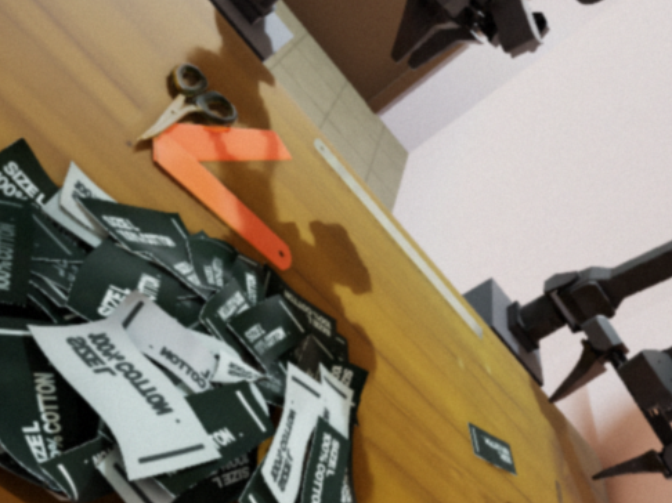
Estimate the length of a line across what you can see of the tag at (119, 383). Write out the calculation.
Actual span ~ 9.2 cm
Opposite edges: (79, 324), (177, 469)
Apparent span = sqrt((177 - 79)**2 + (469 - 324)**2) = 175 px
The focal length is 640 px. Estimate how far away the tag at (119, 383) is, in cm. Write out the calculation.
Depth = focal length * actual span / apparent span = 640 * 9.2 / 175 = 33.6 cm
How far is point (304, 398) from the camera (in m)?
0.43
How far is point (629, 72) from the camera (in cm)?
224.6
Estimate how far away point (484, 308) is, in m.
1.01
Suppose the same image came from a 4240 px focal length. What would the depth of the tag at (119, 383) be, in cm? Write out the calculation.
Depth = focal length * actual span / apparent span = 4240 * 9.2 / 175 = 222.9 cm
